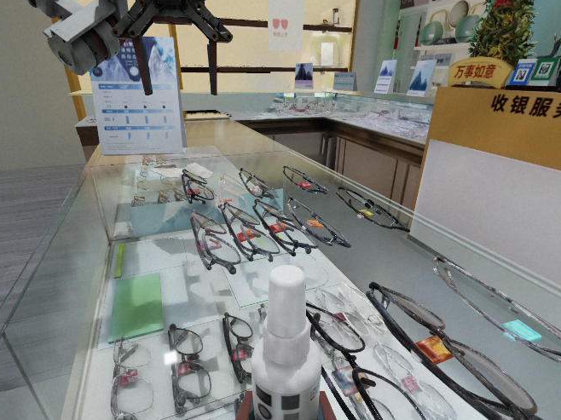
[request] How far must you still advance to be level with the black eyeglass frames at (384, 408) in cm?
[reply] Roughly 0.9 cm.
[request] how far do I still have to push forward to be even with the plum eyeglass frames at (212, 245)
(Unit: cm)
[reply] Roughly 17.9 cm.
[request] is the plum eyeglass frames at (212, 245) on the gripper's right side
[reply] No.
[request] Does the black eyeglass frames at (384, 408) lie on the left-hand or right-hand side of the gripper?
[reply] Right.
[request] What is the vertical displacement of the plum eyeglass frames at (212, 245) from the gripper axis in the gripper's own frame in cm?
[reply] Up by 8.9 cm.
